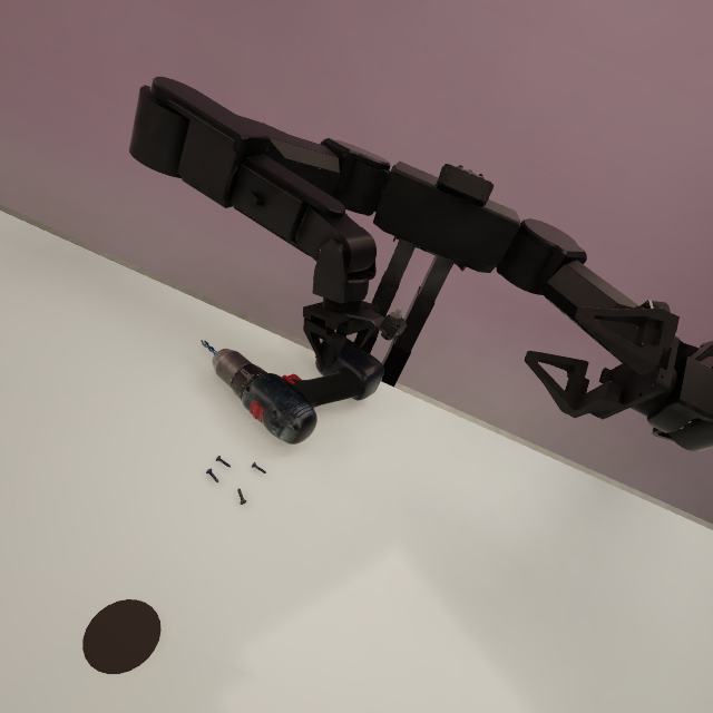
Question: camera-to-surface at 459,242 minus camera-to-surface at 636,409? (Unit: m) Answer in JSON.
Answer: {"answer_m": 0.416}

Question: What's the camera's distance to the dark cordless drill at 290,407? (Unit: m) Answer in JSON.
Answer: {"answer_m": 0.547}

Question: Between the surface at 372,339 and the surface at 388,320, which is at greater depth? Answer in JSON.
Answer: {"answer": "surface at 372,339"}

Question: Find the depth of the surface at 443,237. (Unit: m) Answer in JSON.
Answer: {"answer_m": 0.896}

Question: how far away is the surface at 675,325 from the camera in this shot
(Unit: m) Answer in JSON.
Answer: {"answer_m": 0.428}

